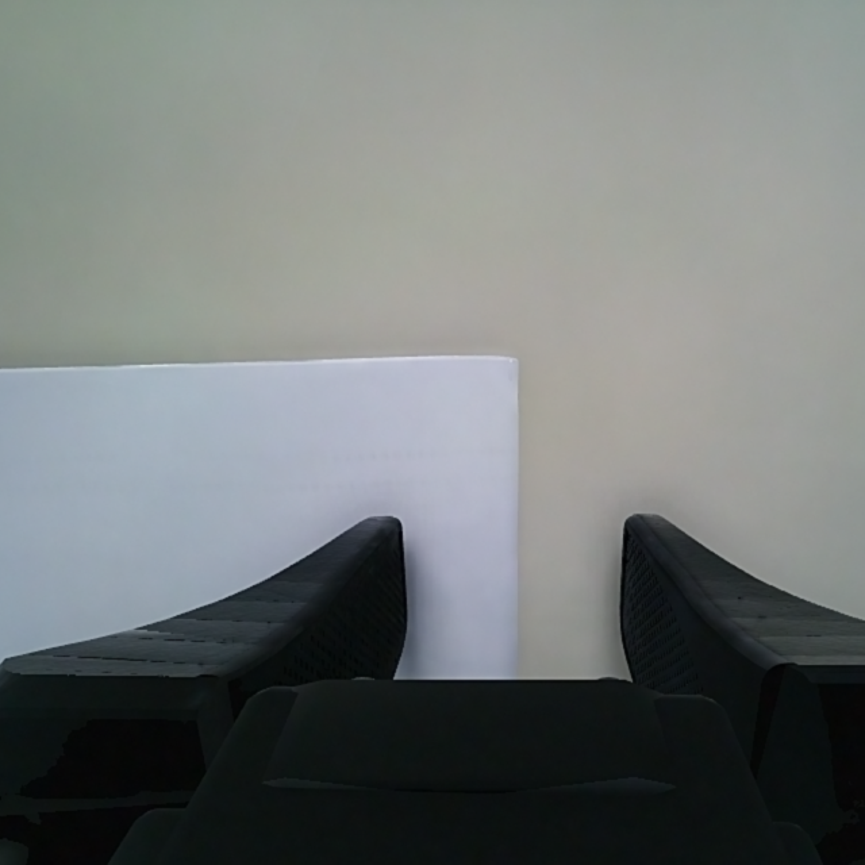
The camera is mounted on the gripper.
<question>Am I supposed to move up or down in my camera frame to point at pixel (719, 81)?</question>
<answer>up</answer>
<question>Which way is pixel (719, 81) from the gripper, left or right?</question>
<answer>right</answer>
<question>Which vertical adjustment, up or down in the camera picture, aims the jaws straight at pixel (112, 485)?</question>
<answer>up</answer>
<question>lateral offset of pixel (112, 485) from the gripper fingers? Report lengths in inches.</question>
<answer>left 3.0</answer>
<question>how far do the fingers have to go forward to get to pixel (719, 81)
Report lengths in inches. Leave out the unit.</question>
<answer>0.4</answer>
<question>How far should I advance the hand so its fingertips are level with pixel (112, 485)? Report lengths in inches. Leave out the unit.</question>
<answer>0.3</answer>
